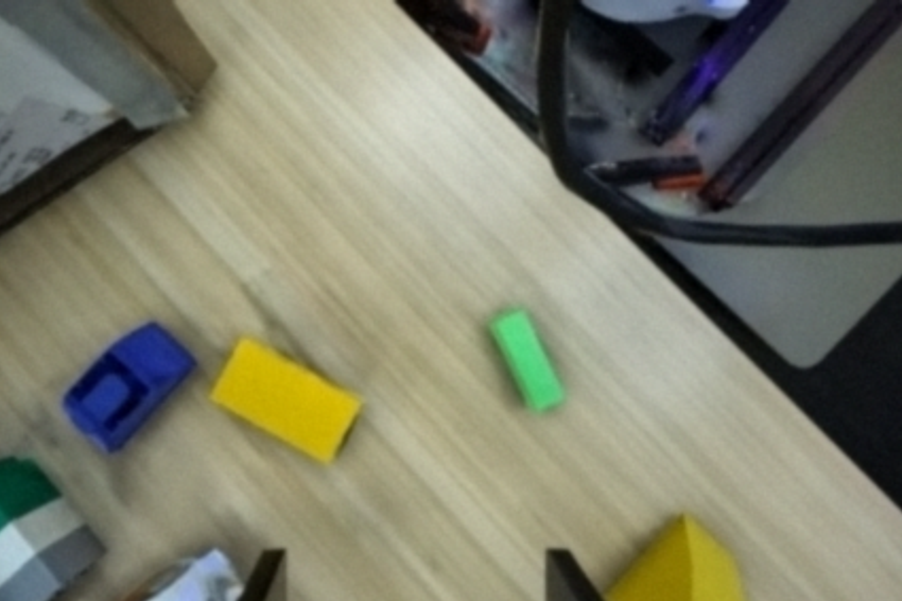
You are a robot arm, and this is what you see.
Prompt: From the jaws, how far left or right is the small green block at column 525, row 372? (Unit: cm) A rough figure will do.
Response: right: 6

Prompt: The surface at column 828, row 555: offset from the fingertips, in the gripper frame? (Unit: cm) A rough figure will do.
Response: right: 21, down: 4, forward: 6

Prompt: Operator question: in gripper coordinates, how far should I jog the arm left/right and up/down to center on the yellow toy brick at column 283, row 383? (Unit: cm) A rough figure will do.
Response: left: 6, up: 5

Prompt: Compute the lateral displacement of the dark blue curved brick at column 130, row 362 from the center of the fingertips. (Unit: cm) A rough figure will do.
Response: left: 13

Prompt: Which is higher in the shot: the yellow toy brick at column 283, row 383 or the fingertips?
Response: the yellow toy brick at column 283, row 383

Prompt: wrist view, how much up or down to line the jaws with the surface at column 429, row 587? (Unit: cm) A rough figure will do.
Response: down: 6

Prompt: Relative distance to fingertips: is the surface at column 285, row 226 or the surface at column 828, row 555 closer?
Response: surface at column 285, row 226

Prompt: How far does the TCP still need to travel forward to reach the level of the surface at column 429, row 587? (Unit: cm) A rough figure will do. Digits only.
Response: 7

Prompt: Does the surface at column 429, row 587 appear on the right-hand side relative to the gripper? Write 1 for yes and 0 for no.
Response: 1

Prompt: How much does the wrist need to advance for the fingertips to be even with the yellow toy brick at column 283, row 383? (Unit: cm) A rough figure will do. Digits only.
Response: 5

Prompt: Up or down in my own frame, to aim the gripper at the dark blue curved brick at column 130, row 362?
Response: up

